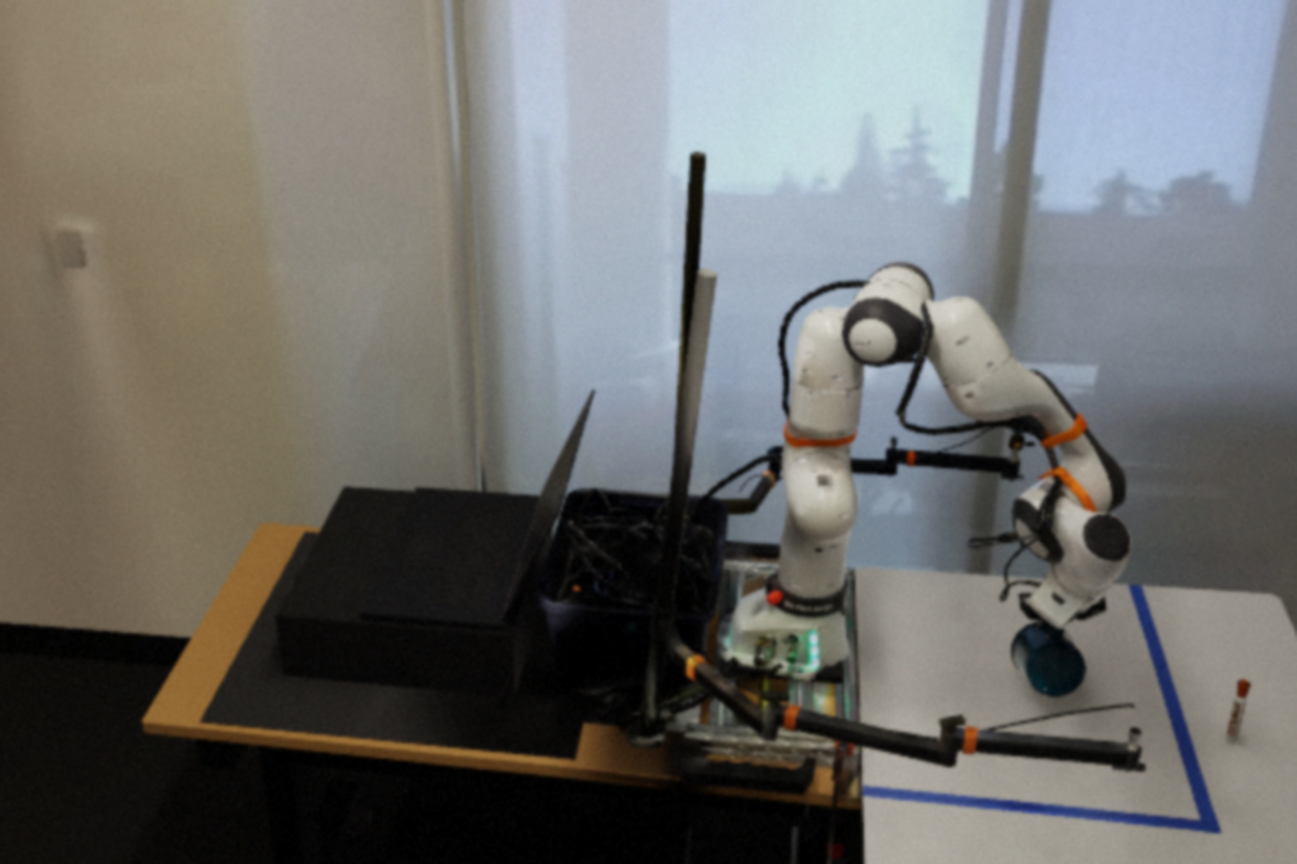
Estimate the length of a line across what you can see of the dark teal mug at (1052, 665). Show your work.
Real size ≈ 13.2 cm
Edge pixels: (1023, 626), (1073, 692)
Size in the image = √((1073 - 1023)² + (692 - 626)²) = 83 px
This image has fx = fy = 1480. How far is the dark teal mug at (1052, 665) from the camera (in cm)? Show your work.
Distance from the camera = focal length · real size / size in the image = 1480 · 13.2 / 83 = 235.4 cm
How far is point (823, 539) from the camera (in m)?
2.31
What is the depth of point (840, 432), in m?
2.30
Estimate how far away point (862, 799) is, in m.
2.28
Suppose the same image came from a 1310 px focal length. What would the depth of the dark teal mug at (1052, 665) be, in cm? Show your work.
Distance from the camera = focal length · real size / size in the image = 1310 · 13.2 / 83 = 208.3 cm
